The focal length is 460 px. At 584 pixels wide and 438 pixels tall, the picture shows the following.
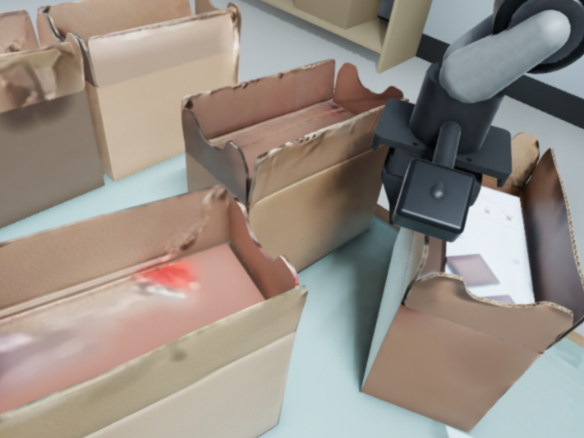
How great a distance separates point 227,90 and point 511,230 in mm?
299

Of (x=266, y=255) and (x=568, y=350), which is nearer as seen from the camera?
(x=266, y=255)

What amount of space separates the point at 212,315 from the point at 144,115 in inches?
14.18

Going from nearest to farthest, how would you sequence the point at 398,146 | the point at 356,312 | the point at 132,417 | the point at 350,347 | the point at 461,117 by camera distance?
1. the point at 132,417
2. the point at 461,117
3. the point at 398,146
4. the point at 350,347
5. the point at 356,312

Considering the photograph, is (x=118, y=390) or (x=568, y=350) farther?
(x=568, y=350)

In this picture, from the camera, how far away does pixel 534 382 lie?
18.58 inches

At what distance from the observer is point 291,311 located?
290 mm

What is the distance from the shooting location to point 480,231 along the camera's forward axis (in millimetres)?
405

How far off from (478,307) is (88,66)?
45.8 cm

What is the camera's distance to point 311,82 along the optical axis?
1.732 ft

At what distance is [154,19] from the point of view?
2.100 ft

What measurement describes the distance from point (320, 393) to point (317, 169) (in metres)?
0.211

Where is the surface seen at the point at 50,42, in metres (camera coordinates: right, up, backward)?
(-0.274, 0.201, -0.525)

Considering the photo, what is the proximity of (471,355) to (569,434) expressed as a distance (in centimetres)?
17.7

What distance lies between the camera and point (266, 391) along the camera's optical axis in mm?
353

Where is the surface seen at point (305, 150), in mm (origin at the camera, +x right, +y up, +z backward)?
(13, 61, -411)

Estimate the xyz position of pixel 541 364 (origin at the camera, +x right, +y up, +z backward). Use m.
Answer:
(0.266, -0.154, -0.489)

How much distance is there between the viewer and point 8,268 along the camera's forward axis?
287mm

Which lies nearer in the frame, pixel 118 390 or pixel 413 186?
pixel 118 390

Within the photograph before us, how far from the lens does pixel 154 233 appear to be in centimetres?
33.1

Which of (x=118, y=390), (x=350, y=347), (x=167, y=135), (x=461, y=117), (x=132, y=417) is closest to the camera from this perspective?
(x=118, y=390)

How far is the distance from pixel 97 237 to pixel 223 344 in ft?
0.374

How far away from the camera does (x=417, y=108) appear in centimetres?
33.5
